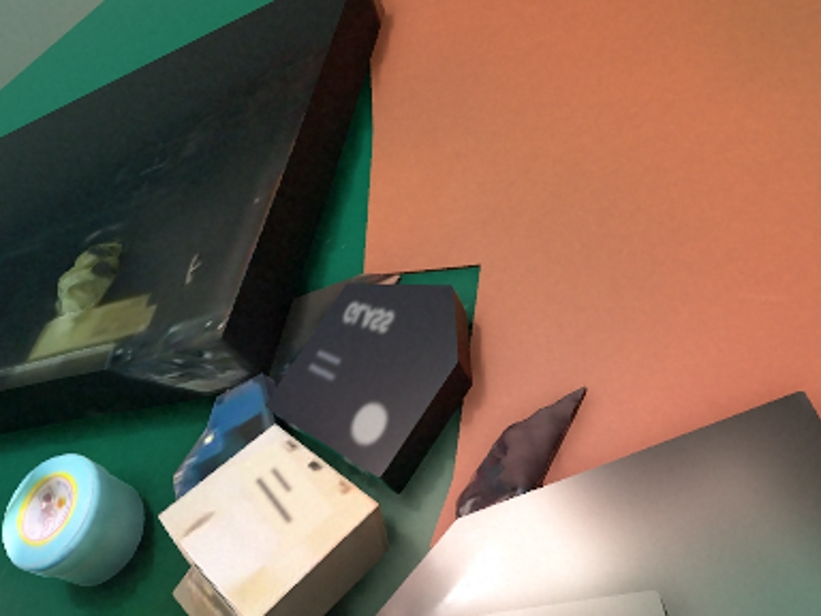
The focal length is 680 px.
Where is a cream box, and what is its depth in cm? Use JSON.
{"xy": [317, 542], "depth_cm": 22.5}
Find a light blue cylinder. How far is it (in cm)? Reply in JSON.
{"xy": [73, 537], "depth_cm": 27.4}
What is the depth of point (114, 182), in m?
0.398
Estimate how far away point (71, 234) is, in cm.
38.9
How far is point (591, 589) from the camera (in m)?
0.196
